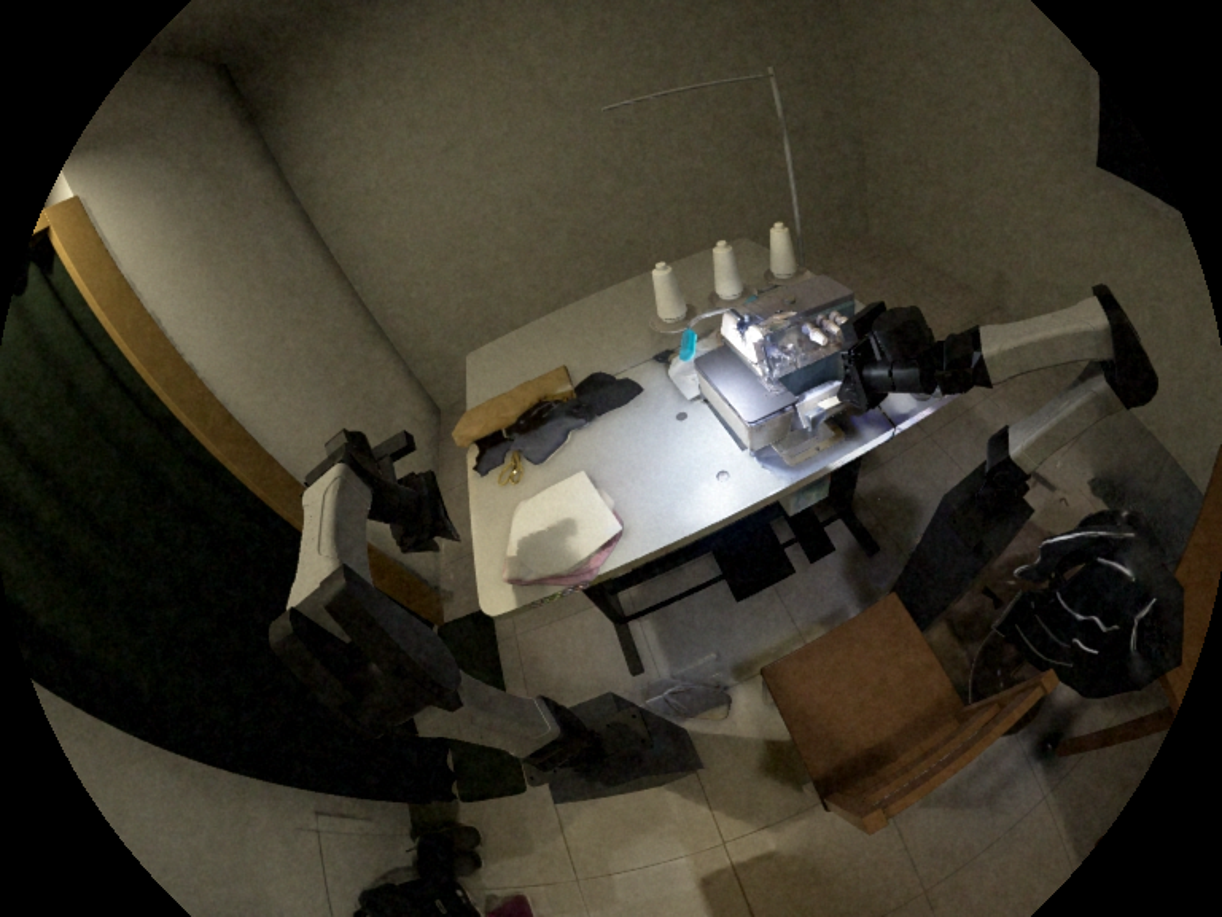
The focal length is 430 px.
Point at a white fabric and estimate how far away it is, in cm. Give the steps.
Position in the image: (565, 530)
Edges: (517, 555), (601, 499)
Size in pixels = √((601 − 517)² + (555 − 499)²) = 101 px
Real size ≈ 18.7 cm
Depth = focal length × real size / size in pixels = 430 × 18.7 / 101 = 79.6 cm
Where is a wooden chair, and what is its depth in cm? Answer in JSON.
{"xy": [901, 712], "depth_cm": 60.1}
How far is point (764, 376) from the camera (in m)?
0.705
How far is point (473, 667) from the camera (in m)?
1.427
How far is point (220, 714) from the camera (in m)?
0.517
